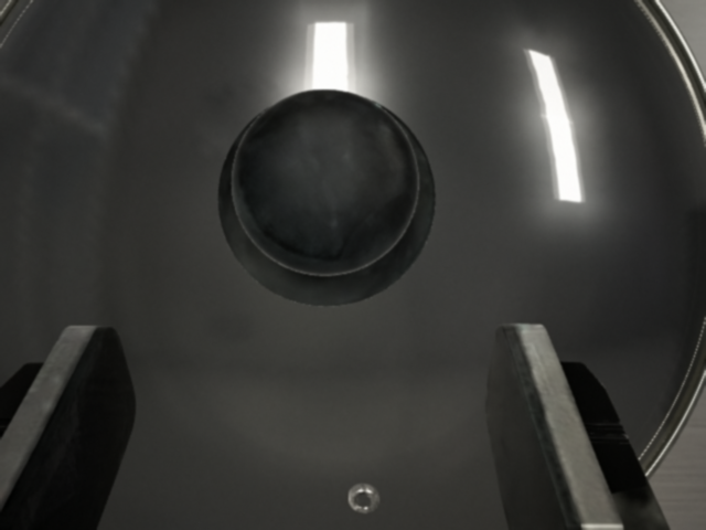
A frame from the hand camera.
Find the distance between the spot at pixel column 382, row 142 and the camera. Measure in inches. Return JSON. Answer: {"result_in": 6}
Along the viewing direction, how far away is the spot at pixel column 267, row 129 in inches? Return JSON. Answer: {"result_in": 6}
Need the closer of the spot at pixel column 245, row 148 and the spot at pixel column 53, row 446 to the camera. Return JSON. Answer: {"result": "spot at pixel column 53, row 446"}
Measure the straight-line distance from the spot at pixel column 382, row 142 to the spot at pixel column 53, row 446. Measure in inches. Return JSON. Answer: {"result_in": 4}
